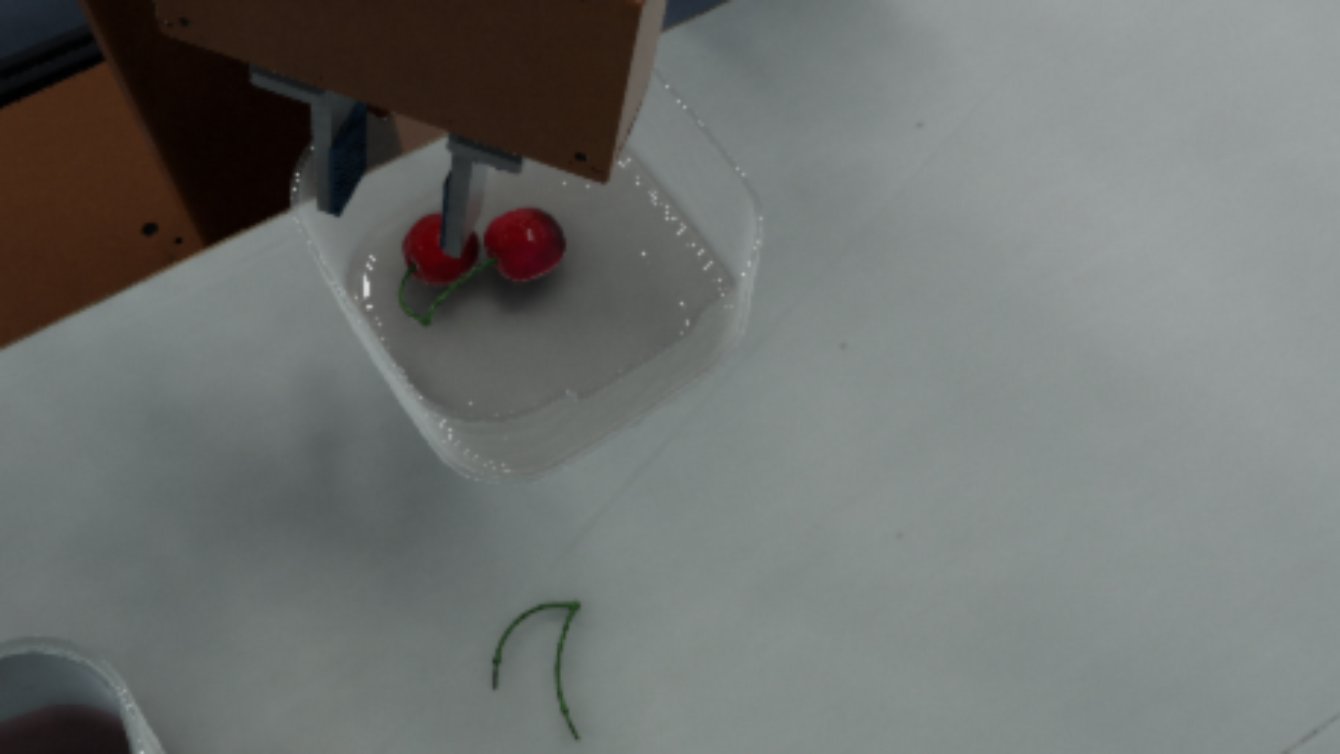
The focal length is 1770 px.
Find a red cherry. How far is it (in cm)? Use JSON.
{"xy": [543, 239], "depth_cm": 71.6}
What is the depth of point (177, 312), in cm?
72.6
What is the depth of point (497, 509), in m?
0.677
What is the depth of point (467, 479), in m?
0.684
